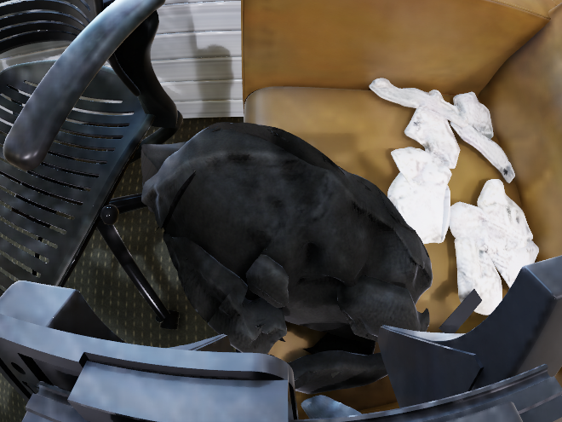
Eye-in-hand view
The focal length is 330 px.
Could you tell me the side and height adjustment to line the gripper up with the black office chair at (134, 82)?
Answer:
0.220 m to the left and 0.100 m up
find the forward offset of point (386, 199) from the fingertips along the tool axis
Answer:
roughly 0.192 m
how far in front of the tool tip is point (392, 171), along the approach
Answer:
roughly 0.373 m
Is the gripper lined up with point (386, 199) to within 0.043 m? Return a boolean.
Answer:
false
